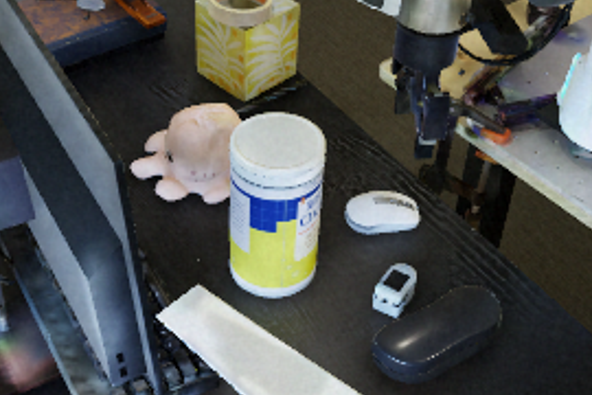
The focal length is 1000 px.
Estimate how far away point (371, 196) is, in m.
1.329
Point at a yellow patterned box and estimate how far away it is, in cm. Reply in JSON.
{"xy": [233, 66], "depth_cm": 149.9}
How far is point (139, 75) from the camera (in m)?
1.564
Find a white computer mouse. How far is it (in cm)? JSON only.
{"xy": [365, 211], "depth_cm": 131.3}
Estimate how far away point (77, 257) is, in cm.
90.4
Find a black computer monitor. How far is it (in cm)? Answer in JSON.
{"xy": [38, 119], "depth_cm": 101.7}
